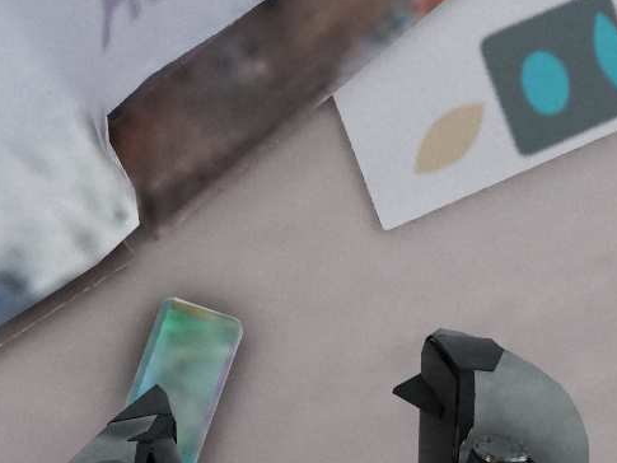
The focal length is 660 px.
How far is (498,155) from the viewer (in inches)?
8.79

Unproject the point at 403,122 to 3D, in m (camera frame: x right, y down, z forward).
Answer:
(0.031, -0.036, 0.218)

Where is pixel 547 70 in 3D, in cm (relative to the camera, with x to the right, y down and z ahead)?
(8.1, -5.4, 22.6)

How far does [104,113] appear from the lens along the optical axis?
188 millimetres

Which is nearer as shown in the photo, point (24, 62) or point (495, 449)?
point (495, 449)

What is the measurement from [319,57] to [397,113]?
0.032 m

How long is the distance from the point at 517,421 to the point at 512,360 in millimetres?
14

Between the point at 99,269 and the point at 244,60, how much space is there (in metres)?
0.077

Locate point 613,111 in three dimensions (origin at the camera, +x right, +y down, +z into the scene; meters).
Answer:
(0.104, -0.041, 0.230)

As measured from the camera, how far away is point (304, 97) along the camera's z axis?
21.0 cm

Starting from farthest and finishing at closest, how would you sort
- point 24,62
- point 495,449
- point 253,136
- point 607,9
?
1. point 607,9
2. point 253,136
3. point 24,62
4. point 495,449

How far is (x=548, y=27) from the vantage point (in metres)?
0.226

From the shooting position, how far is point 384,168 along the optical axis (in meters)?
0.217

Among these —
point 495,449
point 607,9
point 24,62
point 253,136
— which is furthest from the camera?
point 607,9

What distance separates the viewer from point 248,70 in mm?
199

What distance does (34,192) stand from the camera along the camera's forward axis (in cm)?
19.0

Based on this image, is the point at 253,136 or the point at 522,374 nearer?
the point at 522,374

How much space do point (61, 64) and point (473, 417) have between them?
14.6 centimetres

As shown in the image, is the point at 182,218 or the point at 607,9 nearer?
the point at 182,218

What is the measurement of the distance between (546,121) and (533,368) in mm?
134

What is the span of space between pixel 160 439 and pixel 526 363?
6.8cm

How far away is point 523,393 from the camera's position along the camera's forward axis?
0.107 meters

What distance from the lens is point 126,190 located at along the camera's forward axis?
0.637ft
